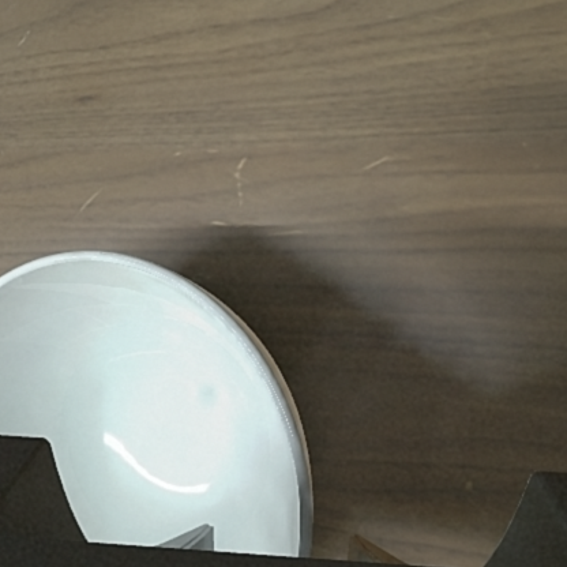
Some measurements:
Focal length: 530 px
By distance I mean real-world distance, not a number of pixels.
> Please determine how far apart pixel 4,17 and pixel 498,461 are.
28.8 centimetres.
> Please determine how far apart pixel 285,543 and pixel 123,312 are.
9.8 centimetres.
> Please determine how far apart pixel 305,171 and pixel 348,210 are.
2.3 centimetres.
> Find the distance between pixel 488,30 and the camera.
18.3 centimetres.
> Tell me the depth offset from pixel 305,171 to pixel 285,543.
-3.3 centimetres.
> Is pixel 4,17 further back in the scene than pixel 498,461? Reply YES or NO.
YES.
